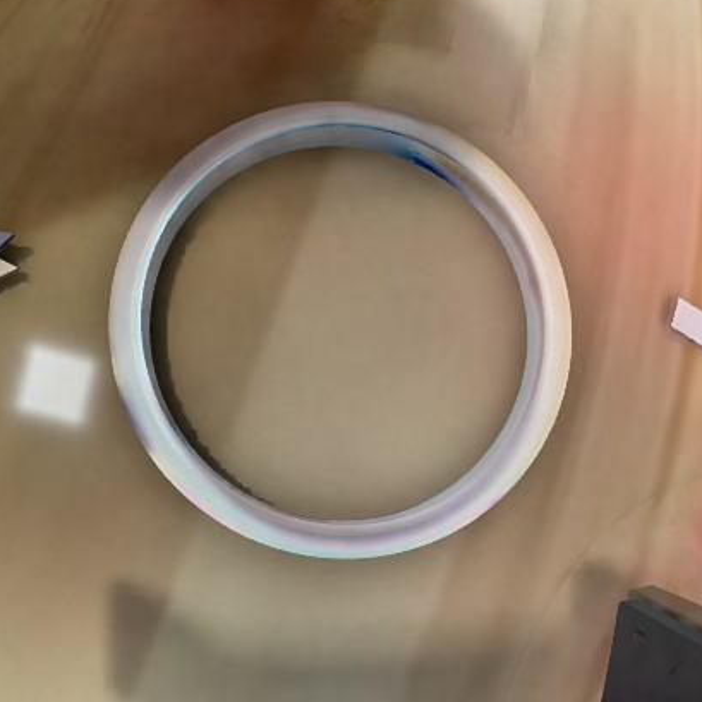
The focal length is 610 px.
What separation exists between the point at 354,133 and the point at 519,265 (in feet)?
0.147

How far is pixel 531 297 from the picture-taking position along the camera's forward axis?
0.407ft

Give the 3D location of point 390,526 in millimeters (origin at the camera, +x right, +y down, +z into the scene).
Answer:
(8, 32, 107)

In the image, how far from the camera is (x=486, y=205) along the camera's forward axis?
12.6cm

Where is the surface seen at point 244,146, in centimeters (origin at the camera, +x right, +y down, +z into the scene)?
(-2.1, -4.1, 11.6)

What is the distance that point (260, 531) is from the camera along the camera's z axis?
0.342 ft

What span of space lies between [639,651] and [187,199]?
0.355 ft

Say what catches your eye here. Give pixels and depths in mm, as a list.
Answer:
- white ring (356, 121): 120 mm

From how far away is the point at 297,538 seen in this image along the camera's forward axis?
10.5 centimetres

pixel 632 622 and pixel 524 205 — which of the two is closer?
pixel 632 622

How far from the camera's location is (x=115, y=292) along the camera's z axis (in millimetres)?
108

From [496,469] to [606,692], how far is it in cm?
5.1

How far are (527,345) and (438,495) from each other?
36 mm

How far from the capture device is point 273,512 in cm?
10.5

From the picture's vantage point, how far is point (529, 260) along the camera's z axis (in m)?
0.121

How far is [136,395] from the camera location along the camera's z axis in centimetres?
10.5
